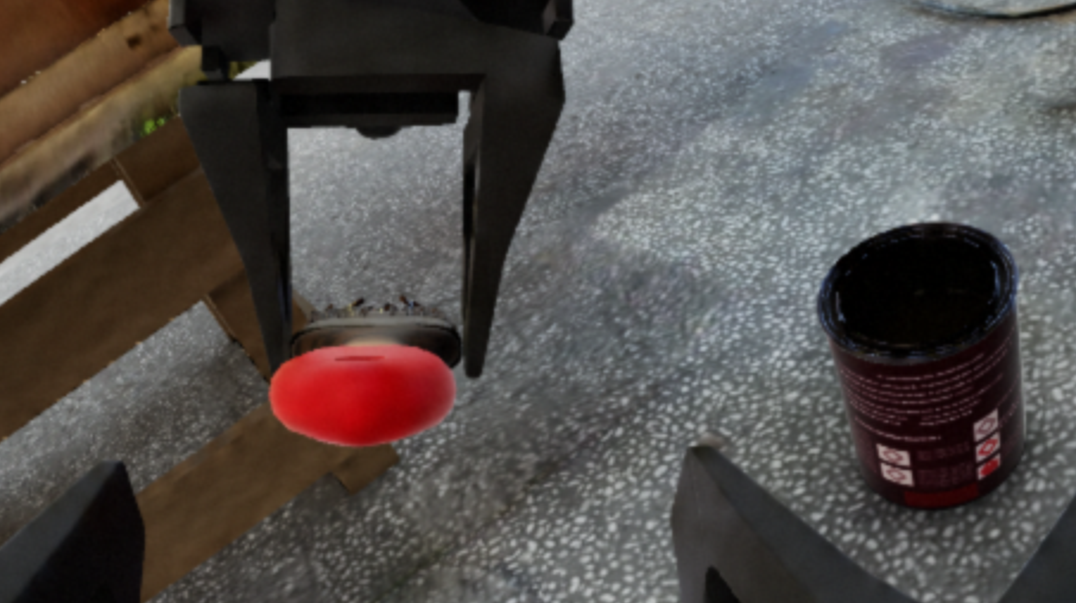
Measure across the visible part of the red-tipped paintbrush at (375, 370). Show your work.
True span: about 2.5 cm
Endpoints: (278, 370), (450, 370)
Span in pixels = 450 - 278 = 172 px
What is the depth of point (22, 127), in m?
0.36
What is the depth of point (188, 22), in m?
0.22
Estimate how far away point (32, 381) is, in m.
0.55
